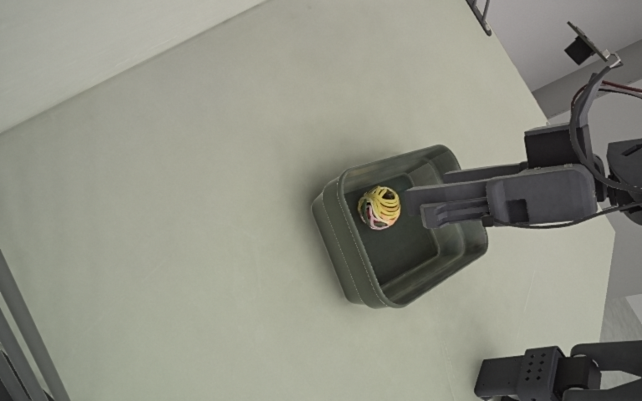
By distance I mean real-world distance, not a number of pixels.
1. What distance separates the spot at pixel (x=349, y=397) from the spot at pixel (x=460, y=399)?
13.5 cm
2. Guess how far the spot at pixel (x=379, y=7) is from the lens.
58.0 cm
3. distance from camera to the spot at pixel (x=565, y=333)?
63.3 cm
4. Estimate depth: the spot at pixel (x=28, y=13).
17.4 cm
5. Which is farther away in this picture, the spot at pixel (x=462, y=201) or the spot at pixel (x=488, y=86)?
the spot at pixel (x=488, y=86)
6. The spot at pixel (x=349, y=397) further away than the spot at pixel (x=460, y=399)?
no
